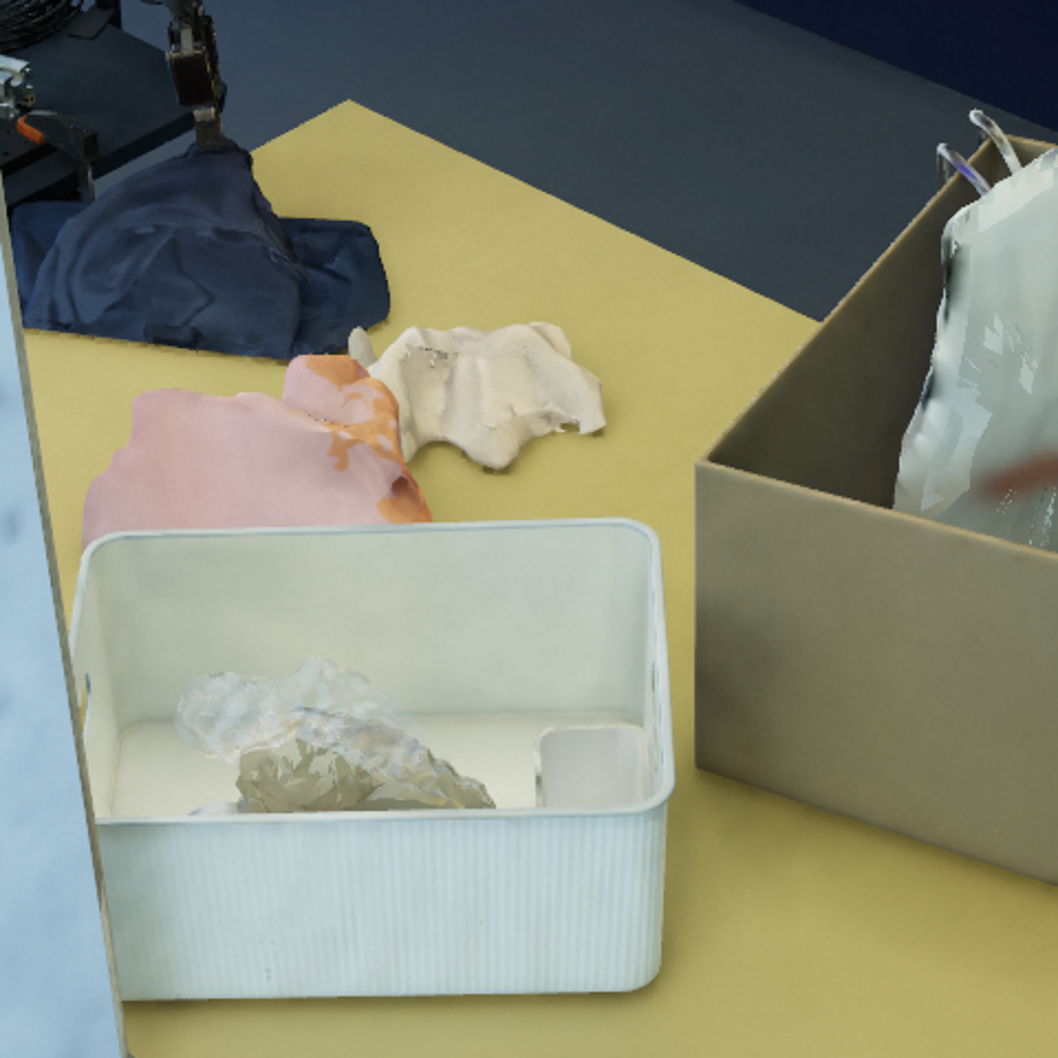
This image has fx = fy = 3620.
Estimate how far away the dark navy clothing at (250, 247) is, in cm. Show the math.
Physical span ≈ 32.5 cm
Edge pixels: (11, 220), (383, 263)
Span in pixels = sqrt((383 - 11)^2 + (263 - 220)^2) = 374 px
Distance = focal length * physical span / span in pixels = 3620 * 32.5 / 374 = 314.6 cm
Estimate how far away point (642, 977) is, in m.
2.257
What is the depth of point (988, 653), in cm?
223.8
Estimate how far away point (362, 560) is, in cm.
241.8
